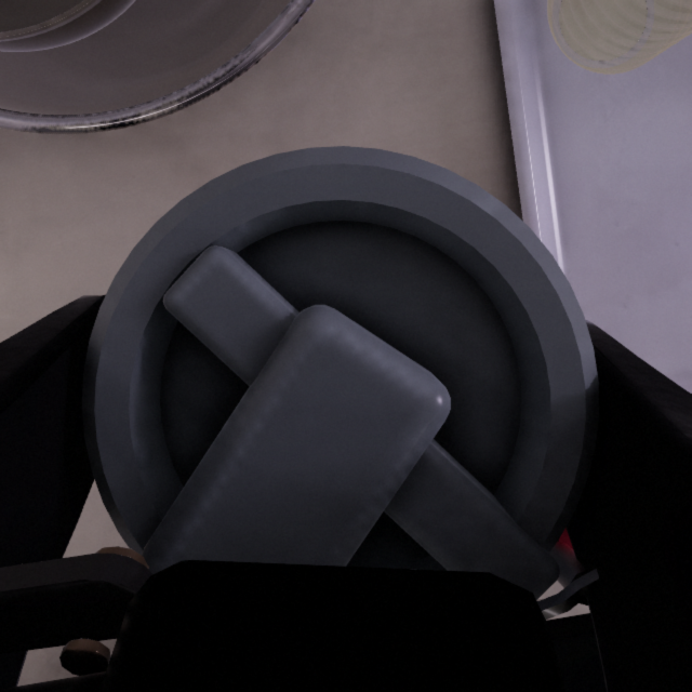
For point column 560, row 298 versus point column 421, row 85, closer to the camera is point column 560, row 298.
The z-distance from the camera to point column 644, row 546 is 9 centimeters.
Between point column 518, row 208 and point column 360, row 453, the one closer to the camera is point column 360, row 453.
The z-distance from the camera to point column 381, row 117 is 31 centimeters.
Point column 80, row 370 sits 10 centimeters from the camera.
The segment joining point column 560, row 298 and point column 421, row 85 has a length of 23 centimeters.
